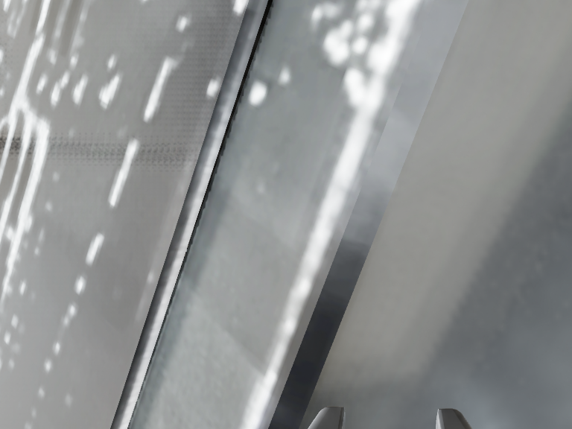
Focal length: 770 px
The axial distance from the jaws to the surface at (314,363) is 0.005 metres.
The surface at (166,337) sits 0.044 metres from the gripper's fingertips.
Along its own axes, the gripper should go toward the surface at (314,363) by 0.011 metres to the left and 0.010 metres up.
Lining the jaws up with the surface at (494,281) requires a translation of 0.019 metres to the right and 0.005 metres up.
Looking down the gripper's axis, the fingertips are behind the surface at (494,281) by 0.034 metres.
